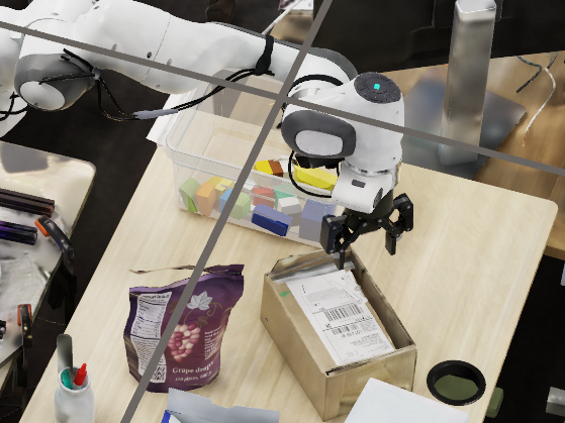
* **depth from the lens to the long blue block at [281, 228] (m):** 4.75
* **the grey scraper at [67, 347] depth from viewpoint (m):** 4.41
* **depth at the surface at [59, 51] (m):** 4.17
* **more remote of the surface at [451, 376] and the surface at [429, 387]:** surface at [451, 376]
